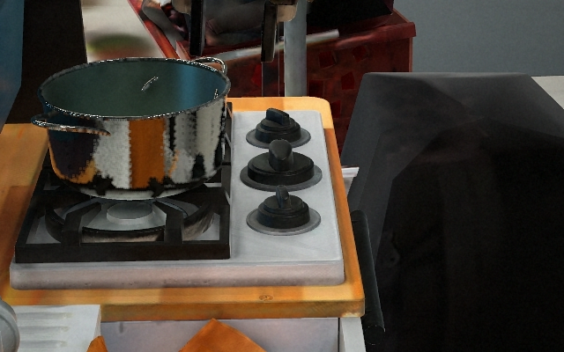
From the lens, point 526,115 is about 176.9 cm away.
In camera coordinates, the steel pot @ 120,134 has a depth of 95.5 cm.
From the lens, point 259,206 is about 100.4 cm away.
